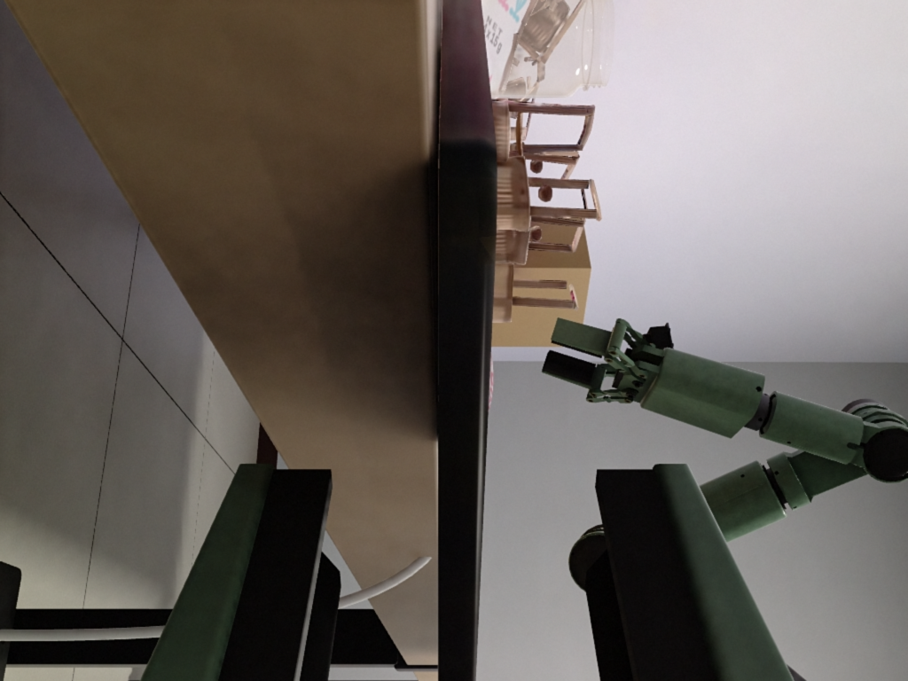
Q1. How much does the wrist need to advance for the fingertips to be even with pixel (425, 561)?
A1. 12.3 cm

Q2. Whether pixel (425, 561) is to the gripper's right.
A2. no

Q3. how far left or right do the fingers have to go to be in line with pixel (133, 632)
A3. left by 10.0 cm

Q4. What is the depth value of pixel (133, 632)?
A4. 28.7 cm

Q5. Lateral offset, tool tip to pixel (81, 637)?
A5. left by 11.6 cm

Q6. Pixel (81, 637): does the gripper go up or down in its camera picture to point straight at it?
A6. down

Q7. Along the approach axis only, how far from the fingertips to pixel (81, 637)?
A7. 10.3 cm

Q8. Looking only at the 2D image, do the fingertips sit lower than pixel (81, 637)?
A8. no

